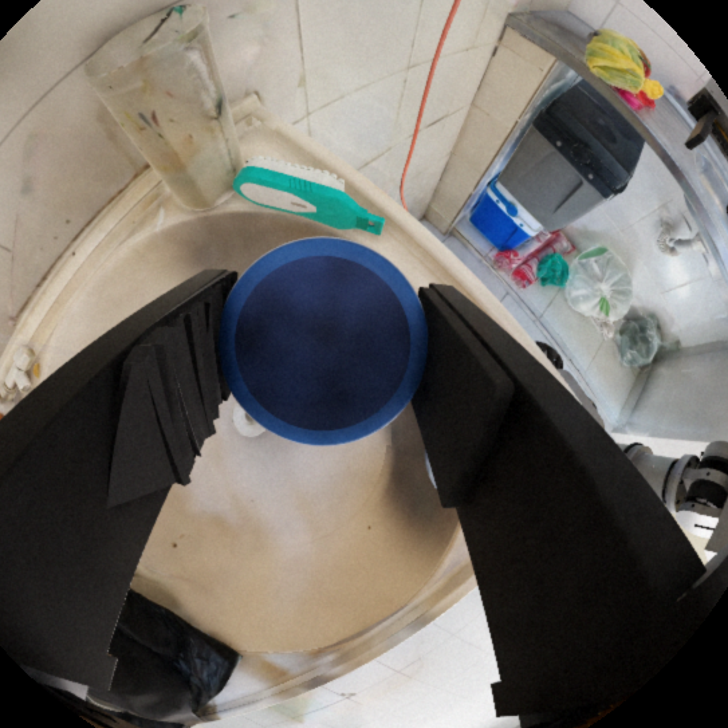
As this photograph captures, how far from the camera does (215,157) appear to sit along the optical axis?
0.190 m

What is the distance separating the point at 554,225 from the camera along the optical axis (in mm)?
844

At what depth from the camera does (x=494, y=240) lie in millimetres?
1182

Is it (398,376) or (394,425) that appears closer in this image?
(398,376)

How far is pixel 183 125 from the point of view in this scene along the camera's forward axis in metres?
0.140

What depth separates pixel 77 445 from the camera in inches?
0.92

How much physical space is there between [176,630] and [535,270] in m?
1.483

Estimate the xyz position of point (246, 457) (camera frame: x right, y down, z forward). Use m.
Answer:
(-0.181, 0.148, 0.451)

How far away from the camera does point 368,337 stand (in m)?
0.066

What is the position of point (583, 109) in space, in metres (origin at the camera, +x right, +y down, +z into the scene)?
(0.617, -0.663, 0.499)

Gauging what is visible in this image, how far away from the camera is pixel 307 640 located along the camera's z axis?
24.2 centimetres

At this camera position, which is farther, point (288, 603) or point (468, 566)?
point (288, 603)

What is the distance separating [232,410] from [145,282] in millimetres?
239

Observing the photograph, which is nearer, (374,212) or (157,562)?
(374,212)

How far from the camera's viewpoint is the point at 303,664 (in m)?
0.225

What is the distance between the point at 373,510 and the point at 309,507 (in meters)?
0.104

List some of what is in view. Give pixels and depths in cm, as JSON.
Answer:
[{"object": "white tied bag", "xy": [599, 284], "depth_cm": 104.3}, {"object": "tall plastic container", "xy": [168, 106], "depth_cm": 11.9}]

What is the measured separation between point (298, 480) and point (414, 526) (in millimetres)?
208
